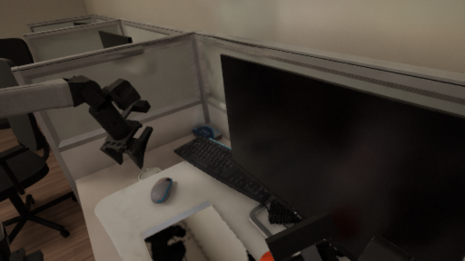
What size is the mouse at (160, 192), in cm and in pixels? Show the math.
Actual span ~ 9.4 cm
Opposite edges: (155, 203), (168, 177)
Apparent span = sqrt((168 - 155)**2 + (203 - 177)**2) = 29 px
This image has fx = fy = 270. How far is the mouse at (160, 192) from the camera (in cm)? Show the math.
Distance = focal length * actual span / apparent span = 270 * 9.4 / 29 = 87.5 cm
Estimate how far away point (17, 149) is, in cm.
147.0
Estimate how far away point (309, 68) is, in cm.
68.9
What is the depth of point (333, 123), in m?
0.429
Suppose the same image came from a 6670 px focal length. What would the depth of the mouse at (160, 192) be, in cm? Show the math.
Distance = focal length * actual span / apparent span = 6670 * 9.4 / 29 = 2162.0 cm
